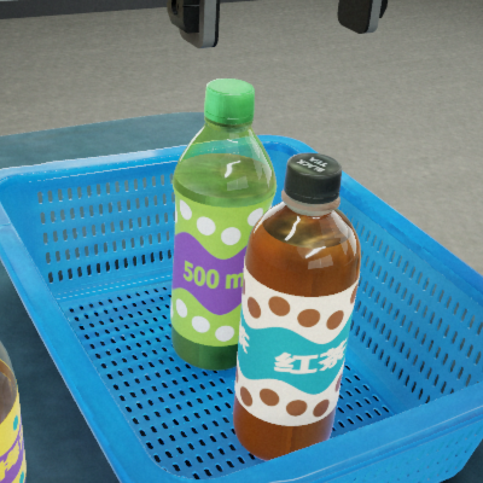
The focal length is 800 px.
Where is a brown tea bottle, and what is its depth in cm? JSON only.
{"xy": [296, 271], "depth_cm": 41.8}
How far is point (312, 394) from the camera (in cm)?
46.3
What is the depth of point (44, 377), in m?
0.549
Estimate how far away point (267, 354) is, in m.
0.449
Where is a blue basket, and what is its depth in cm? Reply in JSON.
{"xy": [446, 440], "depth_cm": 45.6}
